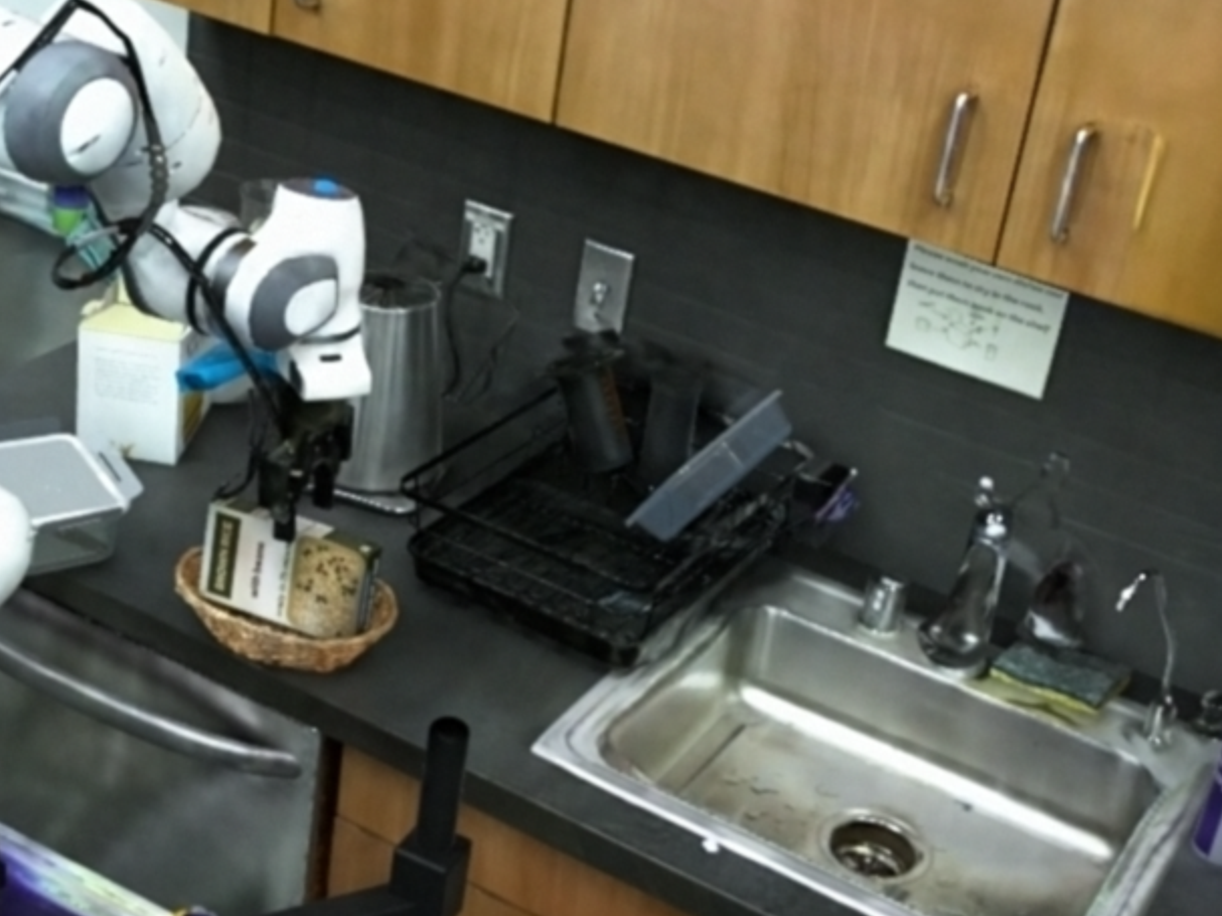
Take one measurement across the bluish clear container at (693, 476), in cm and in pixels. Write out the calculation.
Physical span ≈ 19.7 cm
Edge pixels: (644, 529), (783, 412)
Span in the image = √((783 − 644)² + (529 − 412)²) = 182 px
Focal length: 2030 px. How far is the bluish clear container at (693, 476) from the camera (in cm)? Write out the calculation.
Depth = focal length × physical span ÷ span in the image = 2030 × 19.7 ÷ 182 = 219.7 cm
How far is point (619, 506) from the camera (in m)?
2.323
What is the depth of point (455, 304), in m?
2.489
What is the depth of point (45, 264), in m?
3.077
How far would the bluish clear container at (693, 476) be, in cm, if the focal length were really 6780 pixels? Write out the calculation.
Depth = focal length × physical span ÷ span in the image = 6780 × 19.7 ÷ 182 = 733.9 cm
